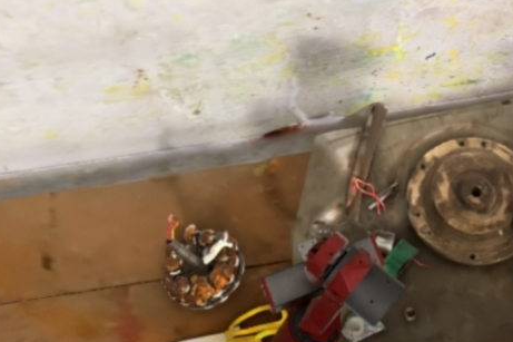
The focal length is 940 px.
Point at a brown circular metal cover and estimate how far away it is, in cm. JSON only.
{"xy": [462, 216], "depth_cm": 153.2}
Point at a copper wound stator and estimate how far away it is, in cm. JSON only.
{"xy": [200, 279], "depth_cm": 152.4}
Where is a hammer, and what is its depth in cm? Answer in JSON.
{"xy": [352, 226], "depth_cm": 155.0}
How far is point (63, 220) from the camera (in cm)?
162.7
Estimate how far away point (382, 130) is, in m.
1.66
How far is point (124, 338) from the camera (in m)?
1.53
